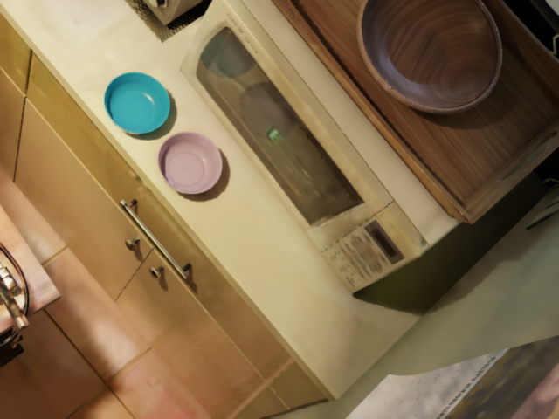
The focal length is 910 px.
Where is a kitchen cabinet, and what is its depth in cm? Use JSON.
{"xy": [61, 101], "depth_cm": 170.8}
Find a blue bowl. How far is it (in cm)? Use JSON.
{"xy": [136, 95], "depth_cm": 164.5}
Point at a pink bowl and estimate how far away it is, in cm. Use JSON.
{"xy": [199, 162], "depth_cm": 164.4}
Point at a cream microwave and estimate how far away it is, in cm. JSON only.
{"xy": [346, 168], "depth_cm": 140.7}
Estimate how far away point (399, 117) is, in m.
1.444
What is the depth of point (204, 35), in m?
1.502
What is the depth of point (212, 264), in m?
1.645
